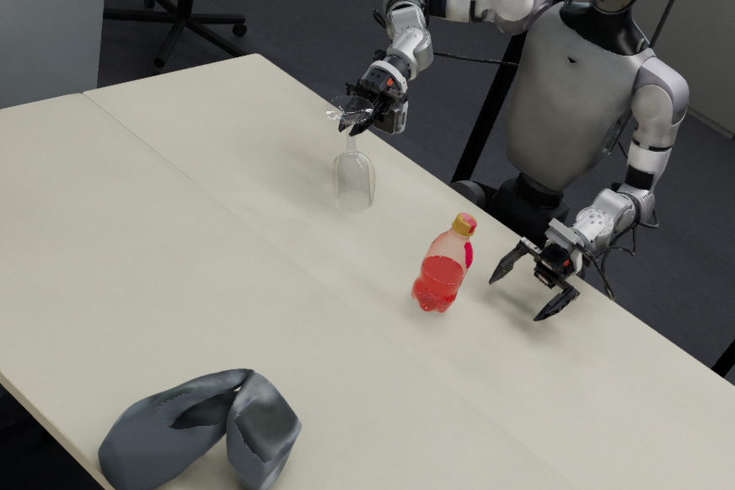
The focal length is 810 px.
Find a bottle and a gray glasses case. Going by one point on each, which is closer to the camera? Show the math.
Bottle: at (447, 268), depth ~ 108.7 cm
Gray glasses case: at (170, 446), depth ~ 77.9 cm
Depths: 77.9 < 108.7
Closer: gray glasses case
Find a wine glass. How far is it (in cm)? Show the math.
Pixel: (355, 179)
Edge pixels: (348, 95), (351, 214)
Size in the image = sqrt((351 - 348)**2 + (214 - 95)**2) = 119 px
Physical size ~ 18.4 cm
Depth = focal length * physical size / size in the image = 810 * 18.4 / 119 = 125.2 cm
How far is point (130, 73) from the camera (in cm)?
282.5
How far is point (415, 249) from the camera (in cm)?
125.4
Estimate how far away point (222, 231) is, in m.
1.13
